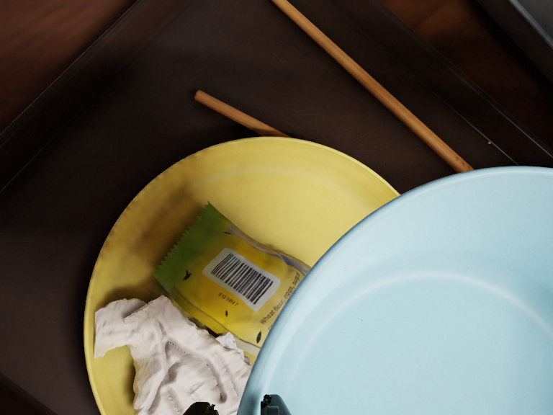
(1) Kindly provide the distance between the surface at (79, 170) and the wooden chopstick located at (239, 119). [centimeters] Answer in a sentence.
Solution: Measured in 3D, the distance from the surface at (79, 170) to the wooden chopstick located at (239, 119) is 8.8 cm.
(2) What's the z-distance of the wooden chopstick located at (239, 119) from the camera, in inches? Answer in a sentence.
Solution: Looking through the camera, the wooden chopstick located at (239, 119) is about 11.1 in away.
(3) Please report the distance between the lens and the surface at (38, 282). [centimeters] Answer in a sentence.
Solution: The camera sees the surface at (38, 282) at a depth of 24.8 cm.
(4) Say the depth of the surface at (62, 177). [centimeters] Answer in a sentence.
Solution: The distance from the camera to the surface at (62, 177) is 26.0 cm.
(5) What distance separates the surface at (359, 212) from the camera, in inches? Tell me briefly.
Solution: The surface at (359, 212) is at a depth of 11.5 in.
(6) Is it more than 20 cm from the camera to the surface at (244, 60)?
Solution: yes
